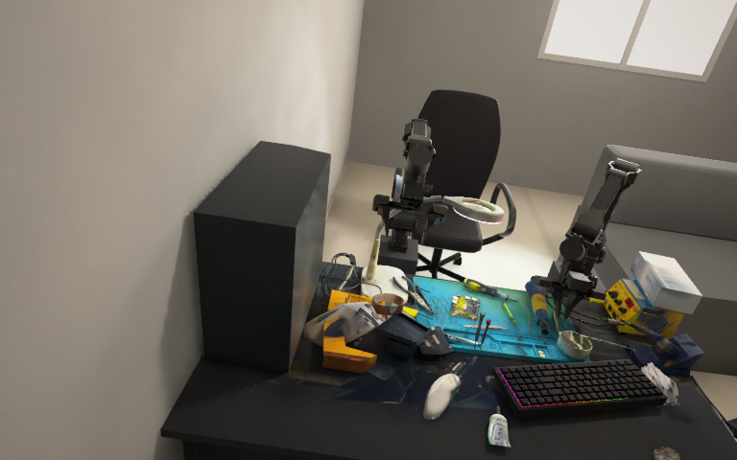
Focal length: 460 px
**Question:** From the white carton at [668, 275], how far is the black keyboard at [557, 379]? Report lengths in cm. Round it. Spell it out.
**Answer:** fifty centimetres

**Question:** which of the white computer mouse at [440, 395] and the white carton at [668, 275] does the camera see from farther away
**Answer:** the white carton

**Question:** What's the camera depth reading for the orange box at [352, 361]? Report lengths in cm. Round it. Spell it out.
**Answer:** one hundred five centimetres

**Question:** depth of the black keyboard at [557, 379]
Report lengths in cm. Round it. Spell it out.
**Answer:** one hundred six centimetres

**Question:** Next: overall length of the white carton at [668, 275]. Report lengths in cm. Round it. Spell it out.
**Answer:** twenty-two centimetres

